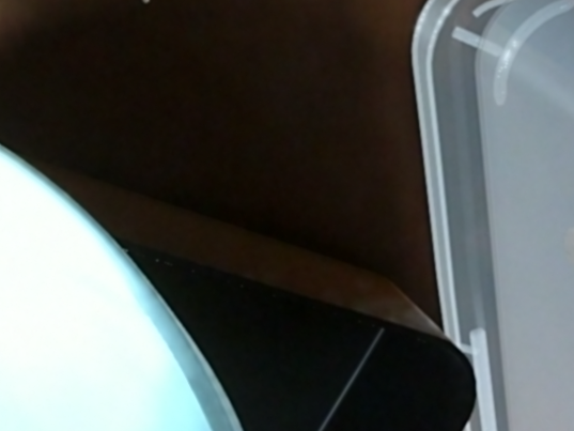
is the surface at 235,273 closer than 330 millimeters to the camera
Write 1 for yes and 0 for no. 1
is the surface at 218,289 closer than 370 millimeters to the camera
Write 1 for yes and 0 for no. 1
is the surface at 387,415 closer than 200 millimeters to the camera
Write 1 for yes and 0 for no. 0
